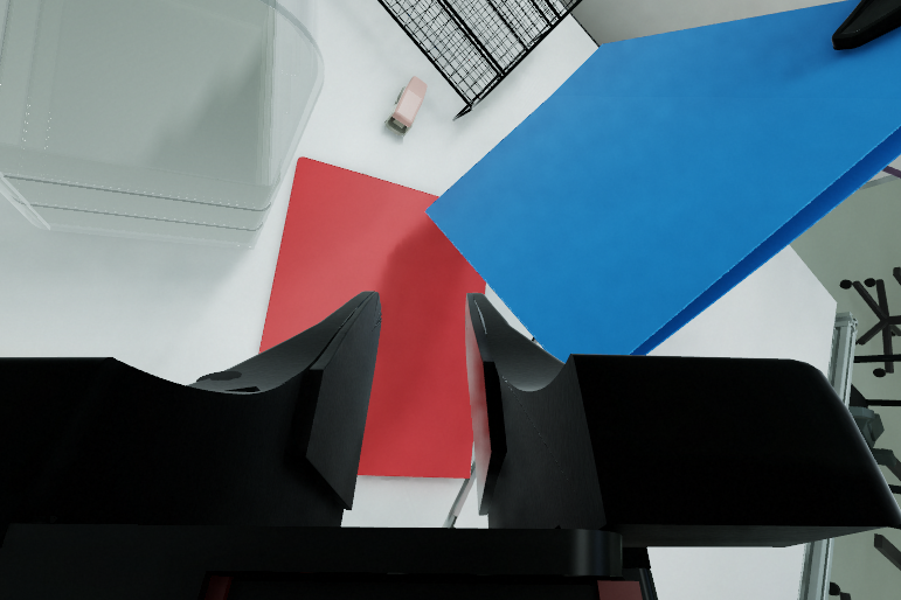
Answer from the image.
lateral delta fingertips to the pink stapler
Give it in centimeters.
4.7 cm left
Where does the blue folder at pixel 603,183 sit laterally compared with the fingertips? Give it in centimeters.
9.8 cm right
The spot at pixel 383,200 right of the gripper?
no
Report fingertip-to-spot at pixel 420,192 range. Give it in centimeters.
40.7 cm
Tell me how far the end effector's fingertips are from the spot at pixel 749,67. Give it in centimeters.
24.0 cm
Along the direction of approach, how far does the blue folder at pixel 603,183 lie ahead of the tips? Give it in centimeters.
12.5 cm
